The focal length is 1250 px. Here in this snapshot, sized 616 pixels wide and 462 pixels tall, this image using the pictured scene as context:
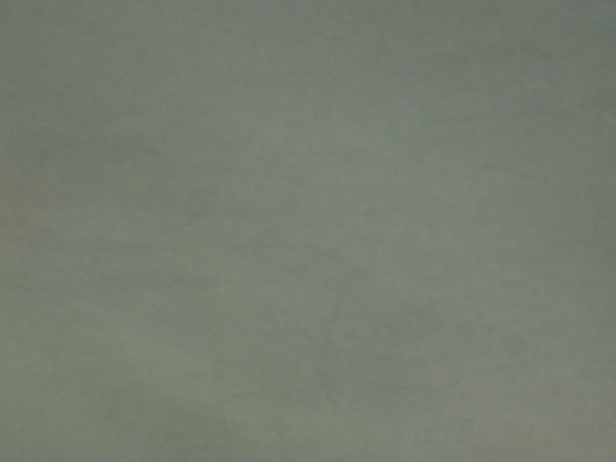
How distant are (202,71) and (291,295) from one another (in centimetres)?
13.0

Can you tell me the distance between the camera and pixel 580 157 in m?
0.545

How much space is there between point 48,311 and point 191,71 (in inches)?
7.10

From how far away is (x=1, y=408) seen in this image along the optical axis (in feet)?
2.372

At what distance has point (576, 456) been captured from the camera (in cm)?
65.3

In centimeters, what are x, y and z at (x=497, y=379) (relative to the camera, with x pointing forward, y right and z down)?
(63.2, 9.5, 7.4)

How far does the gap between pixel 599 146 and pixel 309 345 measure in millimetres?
187

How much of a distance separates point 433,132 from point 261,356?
0.170 meters

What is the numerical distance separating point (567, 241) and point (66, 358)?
28.3 cm

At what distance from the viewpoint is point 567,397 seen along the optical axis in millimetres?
630

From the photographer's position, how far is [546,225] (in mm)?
570

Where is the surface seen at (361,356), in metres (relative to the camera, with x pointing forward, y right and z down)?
(0.641, 0.027, 0.064)

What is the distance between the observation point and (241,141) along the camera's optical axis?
575 mm

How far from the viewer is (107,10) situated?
54.7 cm

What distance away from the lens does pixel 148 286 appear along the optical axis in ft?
2.104

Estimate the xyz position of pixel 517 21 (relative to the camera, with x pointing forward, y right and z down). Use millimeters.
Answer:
(513, 85, -85)

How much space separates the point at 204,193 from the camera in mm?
598
